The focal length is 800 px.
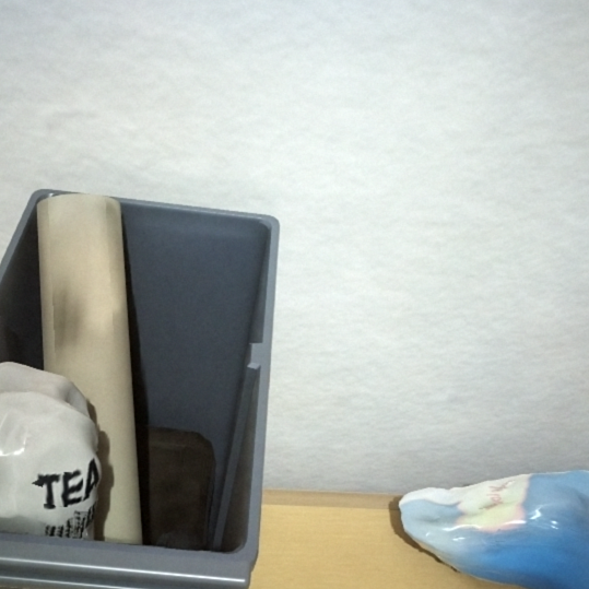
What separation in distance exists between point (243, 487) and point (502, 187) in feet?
0.962

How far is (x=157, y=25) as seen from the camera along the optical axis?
451mm

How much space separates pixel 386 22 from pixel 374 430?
38.6 centimetres

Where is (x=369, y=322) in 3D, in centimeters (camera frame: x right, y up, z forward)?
(5.9, -2.2, 62.9)

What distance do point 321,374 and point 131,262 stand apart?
9.30 inches

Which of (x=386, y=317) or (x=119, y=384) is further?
(x=386, y=317)

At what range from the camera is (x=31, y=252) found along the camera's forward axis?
1.453ft

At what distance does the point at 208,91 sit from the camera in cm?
48.2

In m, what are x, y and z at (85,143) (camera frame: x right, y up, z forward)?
(-0.131, 0.095, 0.502)

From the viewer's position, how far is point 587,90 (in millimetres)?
498

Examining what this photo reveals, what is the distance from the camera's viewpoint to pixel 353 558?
70.9 cm

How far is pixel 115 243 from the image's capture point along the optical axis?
427 mm

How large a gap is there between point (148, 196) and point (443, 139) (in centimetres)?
19.6

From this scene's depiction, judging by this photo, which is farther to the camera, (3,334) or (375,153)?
(375,153)

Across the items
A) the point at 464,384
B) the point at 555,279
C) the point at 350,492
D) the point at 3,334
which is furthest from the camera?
the point at 350,492

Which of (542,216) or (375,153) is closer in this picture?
(375,153)

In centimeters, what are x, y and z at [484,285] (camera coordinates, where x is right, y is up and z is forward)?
(14.3, 0.7, 60.9)

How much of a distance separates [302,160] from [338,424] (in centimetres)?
28.5

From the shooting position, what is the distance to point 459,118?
50.6 cm

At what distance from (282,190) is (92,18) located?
162 mm

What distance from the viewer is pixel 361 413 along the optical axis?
2.324 feet

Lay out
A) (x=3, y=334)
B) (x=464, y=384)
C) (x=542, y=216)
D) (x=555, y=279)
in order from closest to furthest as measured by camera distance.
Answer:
(x=3, y=334) → (x=542, y=216) → (x=555, y=279) → (x=464, y=384)

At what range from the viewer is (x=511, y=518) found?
2.141 ft
